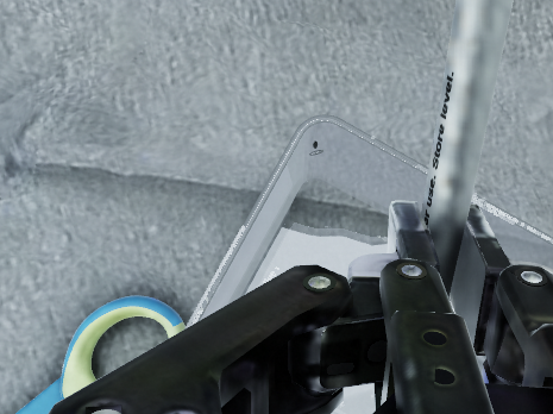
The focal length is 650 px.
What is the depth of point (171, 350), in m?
0.097
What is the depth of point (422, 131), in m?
0.274
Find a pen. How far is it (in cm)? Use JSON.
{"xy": [447, 183], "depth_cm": 14.7}
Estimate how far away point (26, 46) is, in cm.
25.9
